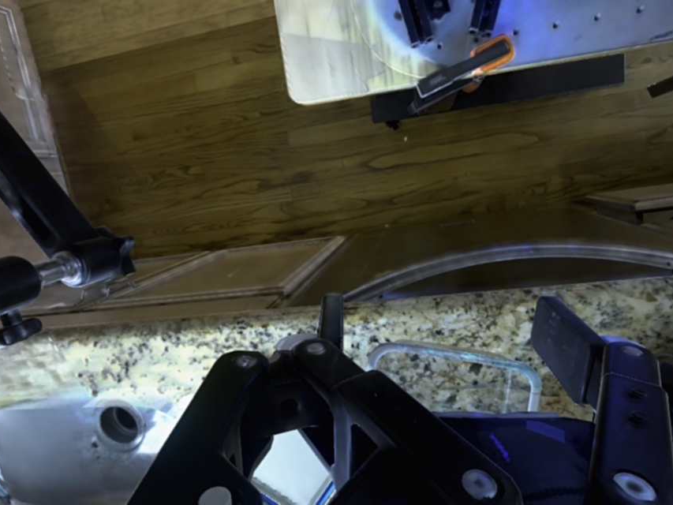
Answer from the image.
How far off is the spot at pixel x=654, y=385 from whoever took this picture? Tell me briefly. I'd estimate 9.1 cm.
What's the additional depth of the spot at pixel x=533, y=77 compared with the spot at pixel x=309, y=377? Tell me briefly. It's 102.4 cm farther away.
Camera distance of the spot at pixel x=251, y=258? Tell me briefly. It's about 115.7 cm away.
